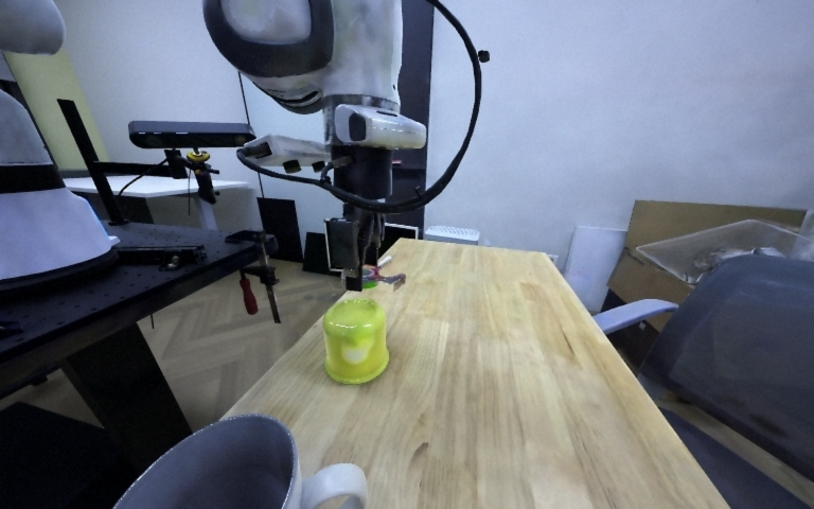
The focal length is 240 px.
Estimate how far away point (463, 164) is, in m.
1.659
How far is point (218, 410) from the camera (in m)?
0.981
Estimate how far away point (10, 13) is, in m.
0.300
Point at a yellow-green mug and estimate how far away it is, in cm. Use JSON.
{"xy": [368, 353], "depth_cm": 32.2}
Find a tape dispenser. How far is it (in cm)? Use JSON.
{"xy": [388, 286], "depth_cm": 32.7}
